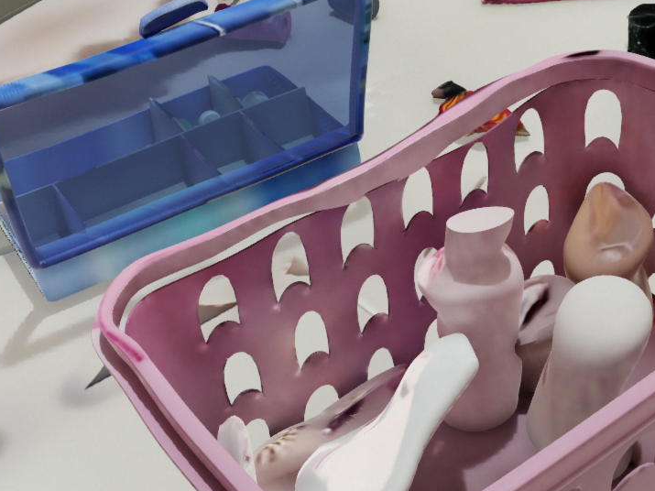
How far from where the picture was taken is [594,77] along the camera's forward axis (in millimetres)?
470

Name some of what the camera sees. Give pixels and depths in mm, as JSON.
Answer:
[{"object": "pink plastic basket", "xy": [172, 352], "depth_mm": 408}, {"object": "pink bottle", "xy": [490, 275], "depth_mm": 397}]

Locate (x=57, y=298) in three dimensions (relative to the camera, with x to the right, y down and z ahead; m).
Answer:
(-0.144, 0.028, 0.593)

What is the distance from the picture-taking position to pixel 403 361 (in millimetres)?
480

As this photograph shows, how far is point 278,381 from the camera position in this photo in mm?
441

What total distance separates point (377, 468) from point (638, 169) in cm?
18.9

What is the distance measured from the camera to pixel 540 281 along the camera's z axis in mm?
468

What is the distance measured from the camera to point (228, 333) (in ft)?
1.373

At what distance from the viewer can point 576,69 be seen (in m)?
0.466

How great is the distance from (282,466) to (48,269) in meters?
0.212

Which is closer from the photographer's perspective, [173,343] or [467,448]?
[173,343]

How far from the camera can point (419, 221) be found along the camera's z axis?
453 mm

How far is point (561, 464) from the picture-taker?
292mm

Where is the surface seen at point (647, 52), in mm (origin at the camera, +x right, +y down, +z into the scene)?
(195, -117, 677)

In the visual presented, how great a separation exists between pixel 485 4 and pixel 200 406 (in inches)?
18.96

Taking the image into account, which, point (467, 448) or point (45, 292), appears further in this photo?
point (45, 292)

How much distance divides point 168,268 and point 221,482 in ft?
0.345
